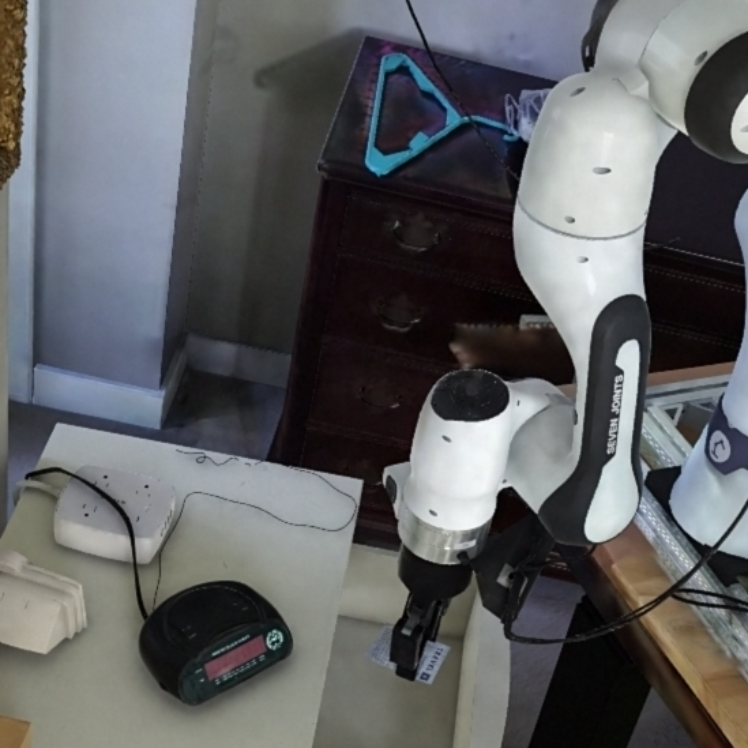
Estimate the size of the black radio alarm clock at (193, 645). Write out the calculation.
Physical span ≈ 13.6 cm
Edges: (147, 670), (272, 604)
Span in pixels = √((272 − 147)² + (670 − 604)²) = 141 px
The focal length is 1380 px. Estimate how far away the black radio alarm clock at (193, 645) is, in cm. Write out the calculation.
Depth = focal length × physical span ÷ span in pixels = 1380 × 13.6 ÷ 141 = 133.1 cm
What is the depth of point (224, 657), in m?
1.302
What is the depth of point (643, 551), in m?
1.553
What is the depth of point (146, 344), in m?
2.528
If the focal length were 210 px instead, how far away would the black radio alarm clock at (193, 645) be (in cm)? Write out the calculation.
Depth = focal length × physical span ÷ span in pixels = 210 × 13.6 ÷ 141 = 20.3 cm
